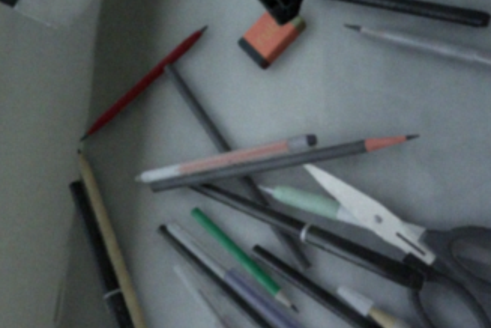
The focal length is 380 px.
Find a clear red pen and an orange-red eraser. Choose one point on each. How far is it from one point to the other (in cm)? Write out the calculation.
Clear red pen: at (256, 152), depth ≈ 23.2 cm
Orange-red eraser: at (274, 36), depth ≈ 25.5 cm
Gap across the image ≈ 7.8 cm
Depth gap = 25.5 - 23.2 = 2.3 cm
Straight-line distance = sqrt(gap across the image^2 + depth gap^2) = sqrt(7.8^2 + 2.3^2) = 8.1 cm
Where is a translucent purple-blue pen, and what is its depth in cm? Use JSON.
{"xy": [192, 242], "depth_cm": 24.2}
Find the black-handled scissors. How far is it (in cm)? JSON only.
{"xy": [430, 238], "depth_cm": 19.1}
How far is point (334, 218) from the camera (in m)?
0.219
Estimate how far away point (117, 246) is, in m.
0.269
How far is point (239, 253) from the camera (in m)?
0.234
